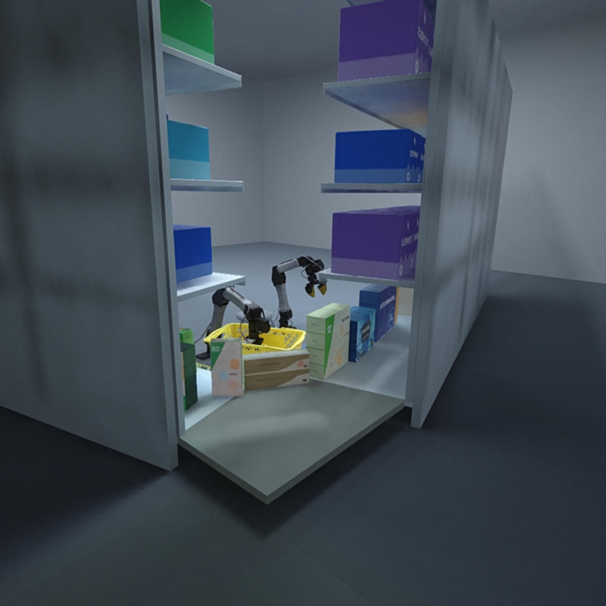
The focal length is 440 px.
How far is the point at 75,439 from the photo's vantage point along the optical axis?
1.729m

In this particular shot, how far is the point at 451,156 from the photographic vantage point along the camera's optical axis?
167.5cm

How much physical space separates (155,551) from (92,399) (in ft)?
2.245

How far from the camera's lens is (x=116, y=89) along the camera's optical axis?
50.22 inches

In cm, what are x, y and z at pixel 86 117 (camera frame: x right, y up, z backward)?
(-67.5, 57.7, -135.4)

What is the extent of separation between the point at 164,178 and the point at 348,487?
45.87 inches

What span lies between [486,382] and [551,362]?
0.587 meters

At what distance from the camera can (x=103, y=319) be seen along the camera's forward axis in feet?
5.010

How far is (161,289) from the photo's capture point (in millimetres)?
1392

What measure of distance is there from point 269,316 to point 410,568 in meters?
1.813

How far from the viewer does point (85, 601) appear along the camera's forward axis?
1.054 m

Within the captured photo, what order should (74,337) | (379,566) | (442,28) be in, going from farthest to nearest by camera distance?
(74,337), (442,28), (379,566)

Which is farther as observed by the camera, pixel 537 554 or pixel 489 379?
pixel 489 379

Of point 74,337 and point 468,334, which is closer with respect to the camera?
point 74,337

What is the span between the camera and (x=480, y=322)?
3.368m

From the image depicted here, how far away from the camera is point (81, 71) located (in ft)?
4.332

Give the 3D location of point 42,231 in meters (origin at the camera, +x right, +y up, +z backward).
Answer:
(-0.942, 0.260, -1.574)
